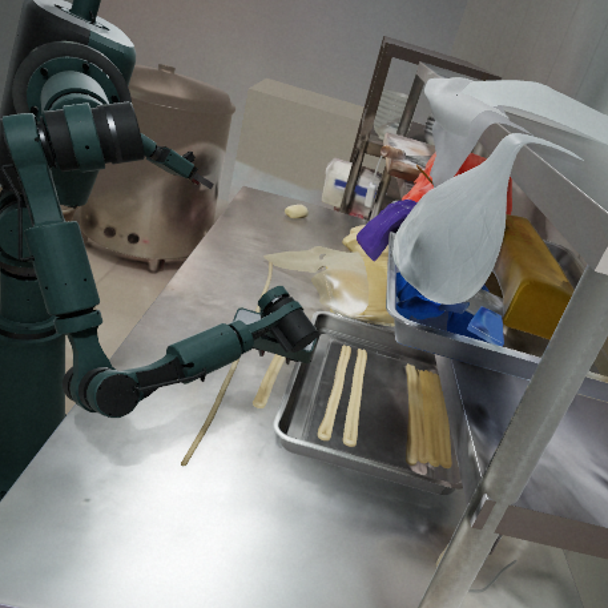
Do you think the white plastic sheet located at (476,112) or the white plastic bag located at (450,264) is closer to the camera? the white plastic bag
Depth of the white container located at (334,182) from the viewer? 234.7 centimeters
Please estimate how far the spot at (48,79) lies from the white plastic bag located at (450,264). 65.4 centimeters
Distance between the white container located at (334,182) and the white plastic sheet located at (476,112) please 153.7 centimeters
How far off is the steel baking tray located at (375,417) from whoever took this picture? 113.3 centimeters
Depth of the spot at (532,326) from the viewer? 83.3 centimeters
